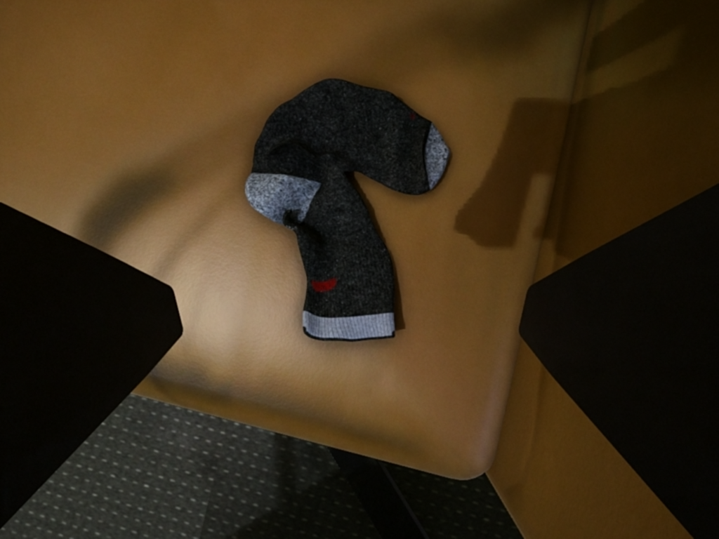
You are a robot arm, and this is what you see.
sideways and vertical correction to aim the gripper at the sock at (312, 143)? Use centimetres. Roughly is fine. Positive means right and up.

(-3, 3)

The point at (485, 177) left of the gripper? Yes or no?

no

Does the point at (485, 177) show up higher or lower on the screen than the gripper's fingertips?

higher

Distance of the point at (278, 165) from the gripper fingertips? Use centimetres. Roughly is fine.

21

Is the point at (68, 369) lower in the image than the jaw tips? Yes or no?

yes

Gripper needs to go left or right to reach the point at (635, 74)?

right

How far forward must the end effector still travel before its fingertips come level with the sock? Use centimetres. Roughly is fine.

20

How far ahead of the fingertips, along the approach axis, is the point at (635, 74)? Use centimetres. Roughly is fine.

18

